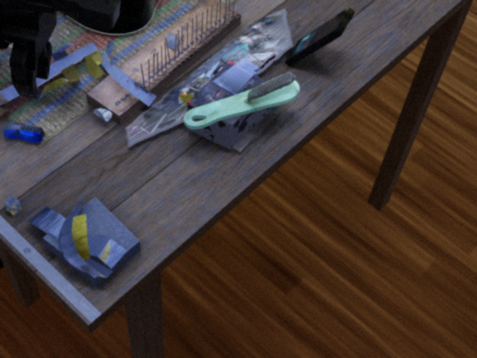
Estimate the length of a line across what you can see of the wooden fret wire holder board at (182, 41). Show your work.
Physical size ≈ 7.7 cm
Edge pixels: (169, 26), (198, 60)
Size in pixels = √((198 − 169)² + (60 − 26)²) = 45 px
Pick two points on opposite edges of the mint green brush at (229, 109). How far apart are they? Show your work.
Physical size ≈ 18.7 cm
Edge pixels: (186, 126), (298, 83)
Size in pixels = √((298 − 186)² + (126 − 83)²) = 120 px
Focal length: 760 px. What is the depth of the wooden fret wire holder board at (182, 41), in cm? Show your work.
Depth = focal length × physical size / size in pixels = 760 × 7.7 / 45 = 130.0 cm
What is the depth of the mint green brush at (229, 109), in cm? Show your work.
Depth = focal length × physical size / size in pixels = 760 × 18.7 / 120 = 118.4 cm
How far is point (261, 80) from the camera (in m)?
1.168
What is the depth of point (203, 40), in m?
1.272
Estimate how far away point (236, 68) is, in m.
1.173
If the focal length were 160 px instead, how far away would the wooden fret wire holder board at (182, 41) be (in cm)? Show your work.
Depth = focal length × physical size / size in pixels = 160 × 7.7 / 45 = 27.4 cm
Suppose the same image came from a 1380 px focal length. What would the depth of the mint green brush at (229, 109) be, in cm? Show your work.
Depth = focal length × physical size / size in pixels = 1380 × 18.7 / 120 = 215.1 cm
